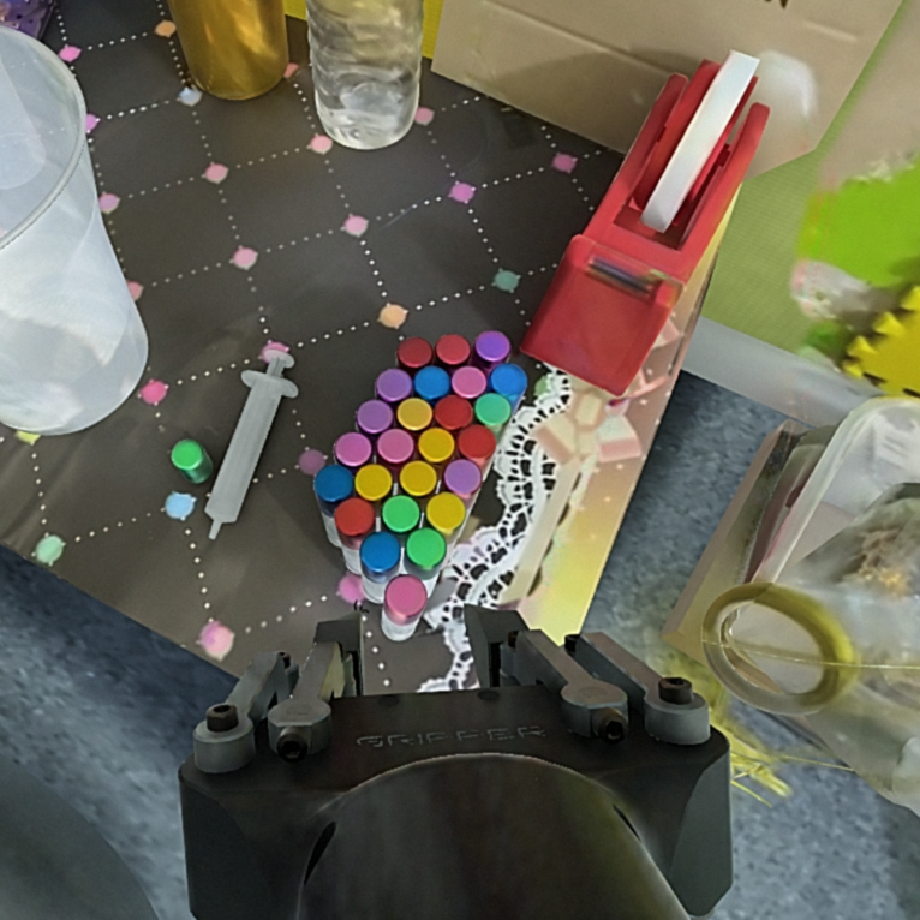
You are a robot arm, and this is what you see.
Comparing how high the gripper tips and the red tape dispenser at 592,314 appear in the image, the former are lower.
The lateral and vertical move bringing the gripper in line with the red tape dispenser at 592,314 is 9.6 centimeters to the right and 11.7 centimeters up.
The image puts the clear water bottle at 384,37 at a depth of 37.0 centimeters.
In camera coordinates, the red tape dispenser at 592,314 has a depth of 33.5 centimeters.
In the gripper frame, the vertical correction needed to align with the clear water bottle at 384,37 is 27.1 centimeters up.
